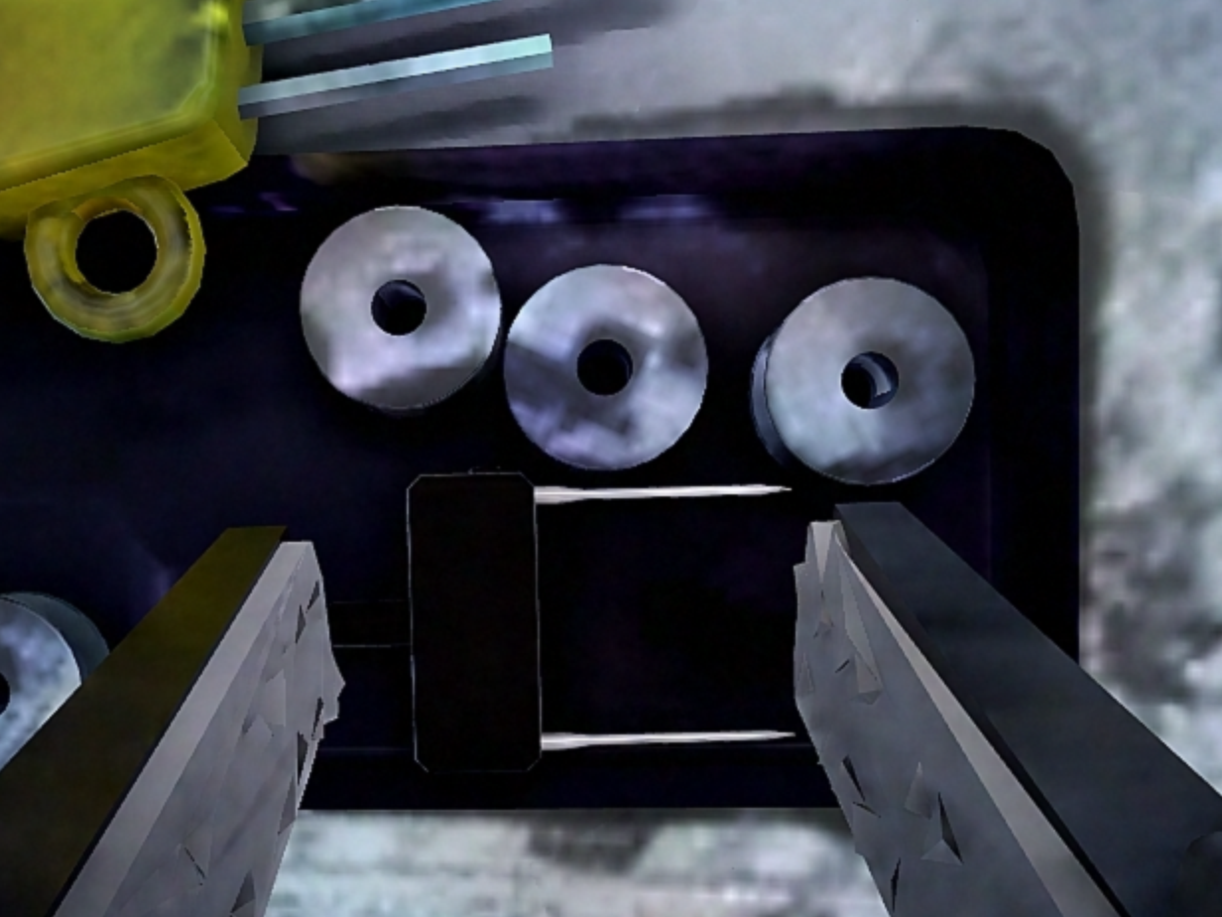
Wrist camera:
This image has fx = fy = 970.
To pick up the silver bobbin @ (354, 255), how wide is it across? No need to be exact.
2 cm
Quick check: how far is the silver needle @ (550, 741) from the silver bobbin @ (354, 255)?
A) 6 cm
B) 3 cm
A
